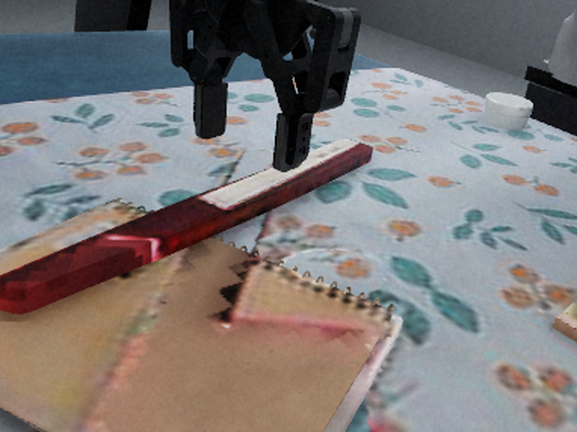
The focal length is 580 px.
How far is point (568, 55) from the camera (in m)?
0.870
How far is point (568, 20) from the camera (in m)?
0.898
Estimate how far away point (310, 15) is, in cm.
32.4
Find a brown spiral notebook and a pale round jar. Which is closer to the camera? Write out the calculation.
Brown spiral notebook: at (225, 367), depth ≈ 26.6 cm
Pale round jar: at (518, 114), depth ≈ 66.7 cm
Compare the depths: 26.6 < 66.7
Answer: brown spiral notebook
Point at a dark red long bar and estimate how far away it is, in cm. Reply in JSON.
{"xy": [27, 292], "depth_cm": 27.0}
